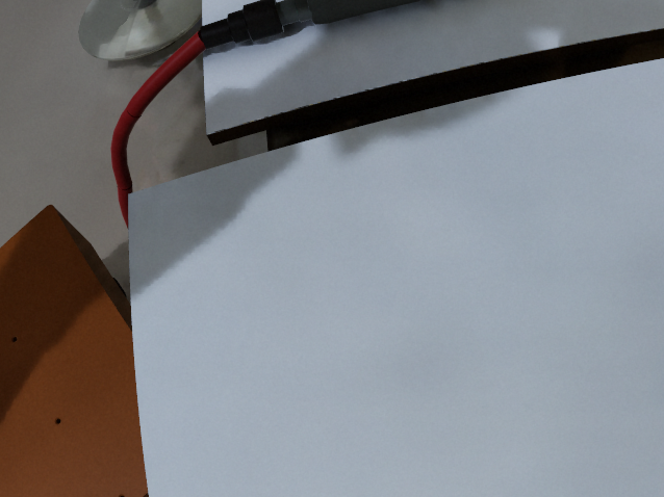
<question>Which is the more faraway one, the red air hose at [120, 141] or the spot at [28, 450]? Reply in plain English.</question>
<answer>It would be the spot at [28, 450].</answer>
<question>Is it more than 200 millimeters from the camera to the white panel at [590, 375]? Return a boolean.</question>
<answer>True</answer>
<question>Please tell me the depth of the spot at [475, 227] as seen from the camera. Reply in plain English.</question>
<answer>Approximately 288 millimeters.</answer>
<question>what is distance of the spot at [470, 348] to the camera
Reply in plain English.</question>
<answer>The camera is 262 millimeters from the spot at [470, 348].</answer>
